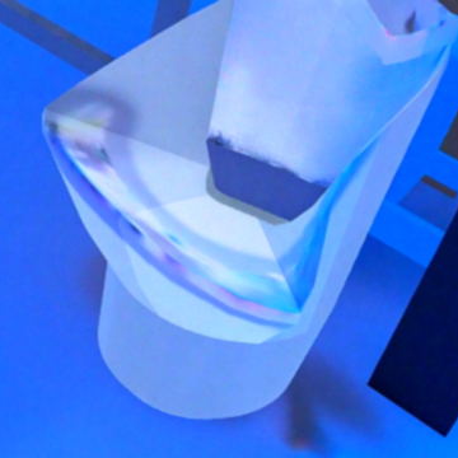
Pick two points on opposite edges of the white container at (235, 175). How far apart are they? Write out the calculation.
Real span ≈ 38.8 cm
Endpoints: (62, 94), (366, 237)
Apparent span = √((366 − 62)² + (237 − 94)²) = 336 px
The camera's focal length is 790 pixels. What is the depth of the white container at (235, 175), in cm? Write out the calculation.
Distance from the camera = focal length × real span / apparent span = 790 × 38.8 / 336 = 91.2 cm
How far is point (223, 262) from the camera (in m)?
0.77
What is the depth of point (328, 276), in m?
0.96
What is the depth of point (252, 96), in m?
0.90
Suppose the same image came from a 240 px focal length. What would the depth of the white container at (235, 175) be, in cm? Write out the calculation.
Distance from the camera = focal length × real span / apparent span = 240 × 38.8 / 336 = 27.7 cm
